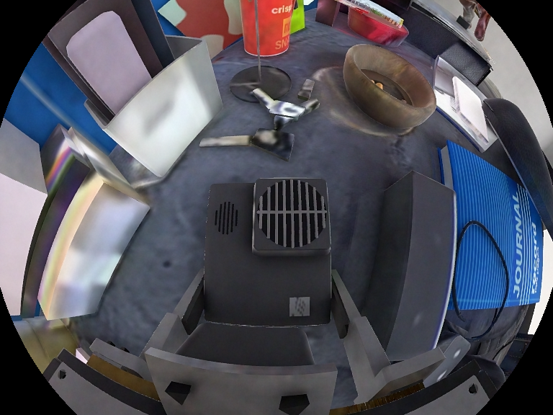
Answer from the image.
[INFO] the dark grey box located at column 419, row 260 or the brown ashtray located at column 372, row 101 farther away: brown ashtray
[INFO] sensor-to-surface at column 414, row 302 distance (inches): 3.5
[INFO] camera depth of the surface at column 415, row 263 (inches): 3.8
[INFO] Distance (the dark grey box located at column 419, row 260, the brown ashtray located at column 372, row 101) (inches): 5.5
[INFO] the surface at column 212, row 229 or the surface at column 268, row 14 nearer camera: surface at column 212, row 229
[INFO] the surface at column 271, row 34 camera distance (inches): 6.8
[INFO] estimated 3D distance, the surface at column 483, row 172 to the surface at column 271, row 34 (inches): 11.9
